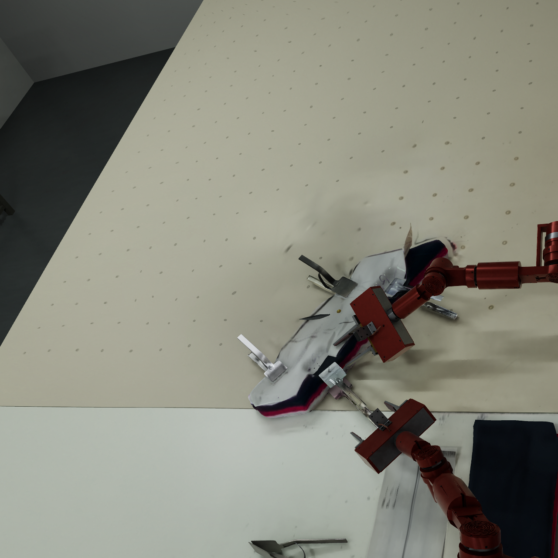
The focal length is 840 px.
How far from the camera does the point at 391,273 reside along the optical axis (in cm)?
213.9

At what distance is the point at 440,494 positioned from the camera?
144.0 cm

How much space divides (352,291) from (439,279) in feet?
1.17

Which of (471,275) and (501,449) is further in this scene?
(471,275)

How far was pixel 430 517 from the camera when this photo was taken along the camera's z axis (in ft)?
5.57

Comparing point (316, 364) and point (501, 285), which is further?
point (316, 364)

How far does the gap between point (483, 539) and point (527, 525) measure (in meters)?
0.34

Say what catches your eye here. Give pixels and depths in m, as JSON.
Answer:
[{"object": "metal clamp", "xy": [260, 547], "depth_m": 1.790}]

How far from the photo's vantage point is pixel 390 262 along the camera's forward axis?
2141mm

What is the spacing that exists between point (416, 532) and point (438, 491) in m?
0.28

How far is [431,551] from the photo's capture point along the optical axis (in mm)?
1650

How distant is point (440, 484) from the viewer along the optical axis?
1.46 metres

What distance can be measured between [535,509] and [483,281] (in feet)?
1.60

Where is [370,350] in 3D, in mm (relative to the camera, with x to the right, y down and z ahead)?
(215, 167, 1970)

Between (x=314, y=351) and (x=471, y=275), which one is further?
(x=314, y=351)

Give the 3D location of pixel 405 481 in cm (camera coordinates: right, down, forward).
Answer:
(26.9, 42.9, 177.8)

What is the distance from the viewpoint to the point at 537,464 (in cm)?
166.6

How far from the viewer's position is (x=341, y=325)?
206.6 cm
